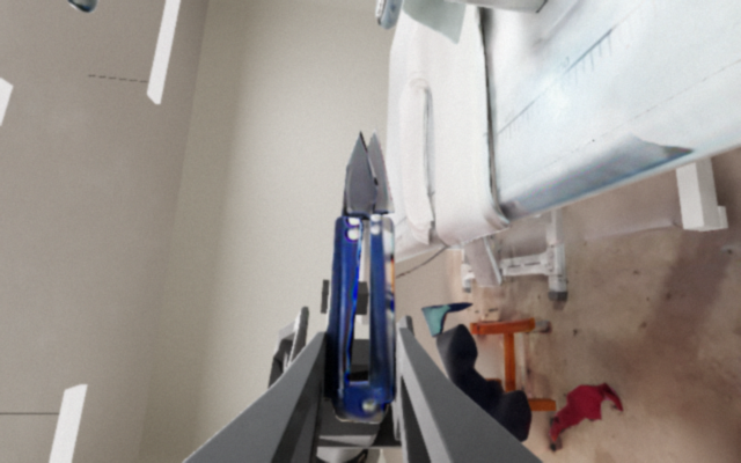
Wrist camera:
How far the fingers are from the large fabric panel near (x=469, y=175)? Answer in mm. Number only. 186
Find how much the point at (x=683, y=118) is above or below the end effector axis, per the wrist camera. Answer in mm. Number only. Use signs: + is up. +70
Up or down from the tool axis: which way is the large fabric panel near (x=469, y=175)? up
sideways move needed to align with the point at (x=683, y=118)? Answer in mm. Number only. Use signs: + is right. +112
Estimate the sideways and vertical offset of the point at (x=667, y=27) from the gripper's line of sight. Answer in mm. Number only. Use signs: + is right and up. +112, +99
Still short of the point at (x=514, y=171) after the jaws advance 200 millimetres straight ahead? no
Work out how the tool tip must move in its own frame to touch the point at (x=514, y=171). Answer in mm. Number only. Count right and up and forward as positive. +99, +26, +124
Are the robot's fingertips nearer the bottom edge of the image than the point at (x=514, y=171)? yes
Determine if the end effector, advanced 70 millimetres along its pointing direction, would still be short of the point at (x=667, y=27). no
